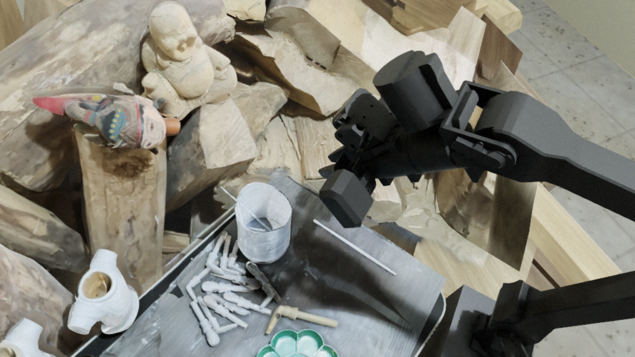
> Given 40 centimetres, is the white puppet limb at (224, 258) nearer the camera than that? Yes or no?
no
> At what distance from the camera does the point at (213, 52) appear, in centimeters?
76.6 centimetres
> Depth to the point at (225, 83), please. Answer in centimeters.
78.8 centimetres
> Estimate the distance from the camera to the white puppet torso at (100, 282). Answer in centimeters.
62.8 centimetres
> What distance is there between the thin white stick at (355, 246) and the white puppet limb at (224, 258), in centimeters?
22.1 centimetres
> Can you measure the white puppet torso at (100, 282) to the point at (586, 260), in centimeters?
94.8 centimetres
